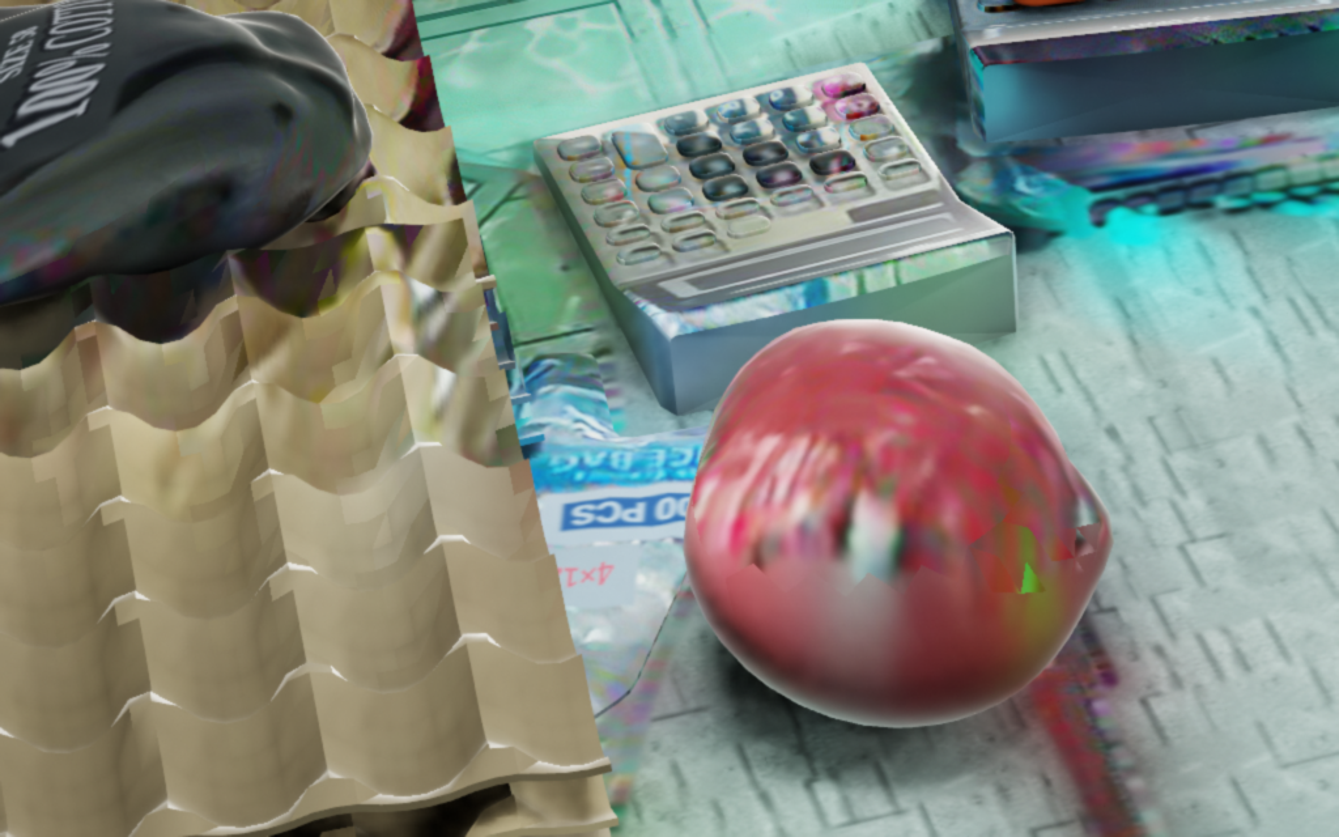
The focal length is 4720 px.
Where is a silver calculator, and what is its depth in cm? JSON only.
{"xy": [718, 243], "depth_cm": 176.6}
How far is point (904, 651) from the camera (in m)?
1.484
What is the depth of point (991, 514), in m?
1.494
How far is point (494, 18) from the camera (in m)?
1.933
